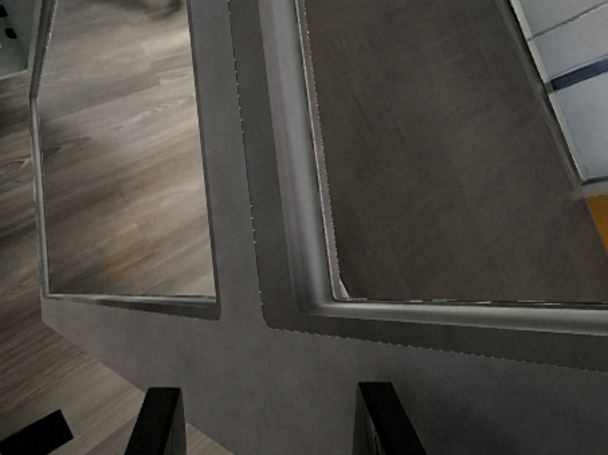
In terms of distance to the camera, between point x=279, y=422 and point x=357, y=379 the larger belongs to point x=279, y=422.
Measured from the camera, point x=257, y=419 is 16 cm away.
The photo places point x=22, y=391 at a depth of 102 cm.
When point x=30, y=289 and point x=314, y=452 are compared by camera distance, the farther is point x=30, y=289.
The estimated depth of point x=251, y=121 from the camera is 16 cm.
The actual distance between point x=30, y=289 and point x=314, y=452 is close to 116 cm.
